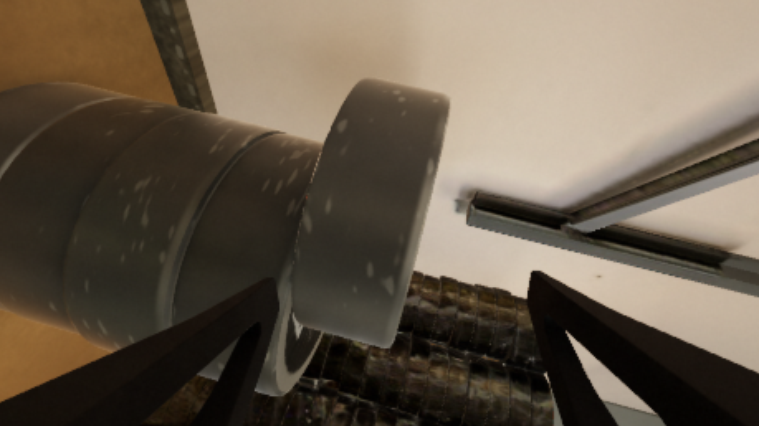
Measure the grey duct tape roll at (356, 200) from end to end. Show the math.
Actual size ≈ 12.5 cm
Edge pixels: (334, 335), (397, 82)
Size in the image = √((397 − 334)² + (335 − 82)²) = 261 px
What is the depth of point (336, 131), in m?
0.143
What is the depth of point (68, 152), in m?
0.164
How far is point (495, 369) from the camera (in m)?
0.328
